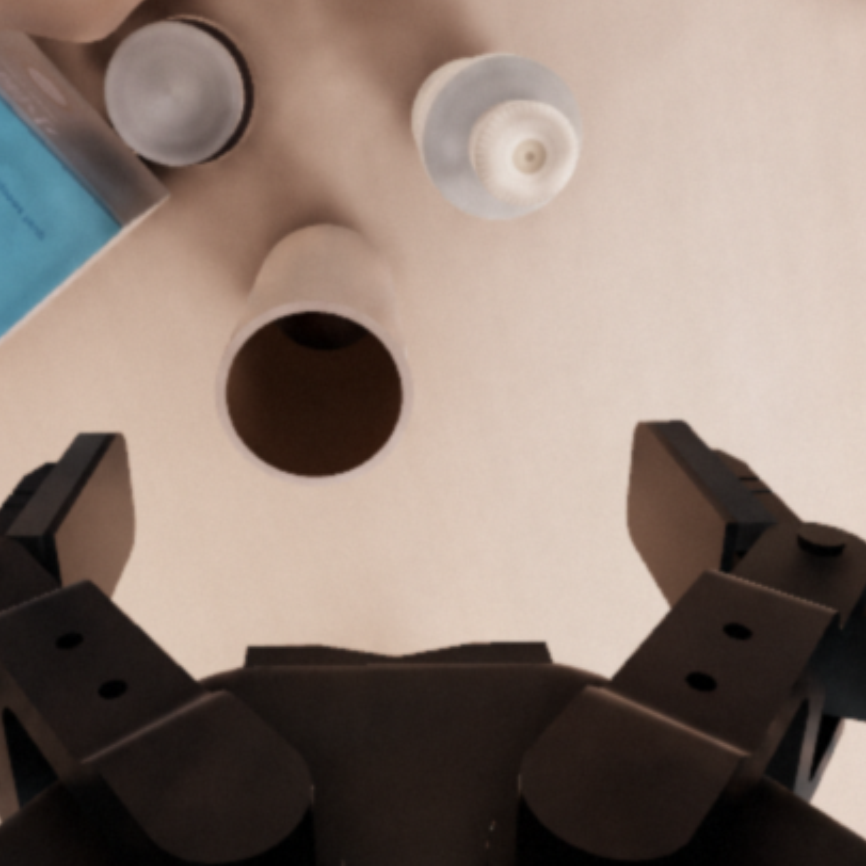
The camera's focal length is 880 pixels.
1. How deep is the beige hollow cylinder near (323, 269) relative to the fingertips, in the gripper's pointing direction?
around 75 millimetres
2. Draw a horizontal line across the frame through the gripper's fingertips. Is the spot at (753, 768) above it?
no
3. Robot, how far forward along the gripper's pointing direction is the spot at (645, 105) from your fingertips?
around 142 millimetres
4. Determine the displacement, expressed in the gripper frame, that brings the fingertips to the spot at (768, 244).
129 millimetres right, then 12 millimetres up, then 142 millimetres forward
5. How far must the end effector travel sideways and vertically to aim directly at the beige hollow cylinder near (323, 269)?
12 millimetres left, then 18 millimetres up
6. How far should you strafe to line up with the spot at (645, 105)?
85 millimetres right
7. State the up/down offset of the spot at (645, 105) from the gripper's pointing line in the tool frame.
54 millimetres up
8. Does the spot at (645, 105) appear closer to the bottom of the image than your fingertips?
no
